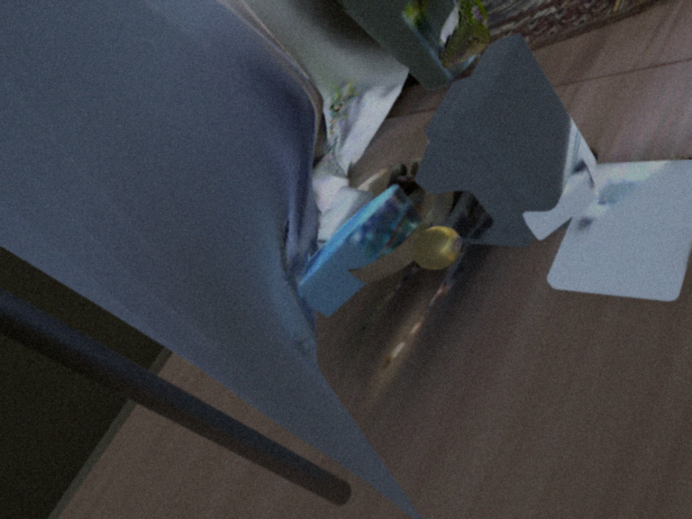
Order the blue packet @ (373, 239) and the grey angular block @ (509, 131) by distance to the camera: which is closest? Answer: the grey angular block
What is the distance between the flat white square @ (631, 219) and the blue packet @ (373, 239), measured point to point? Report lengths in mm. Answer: approx. 281 mm
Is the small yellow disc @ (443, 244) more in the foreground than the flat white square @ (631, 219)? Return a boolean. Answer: false
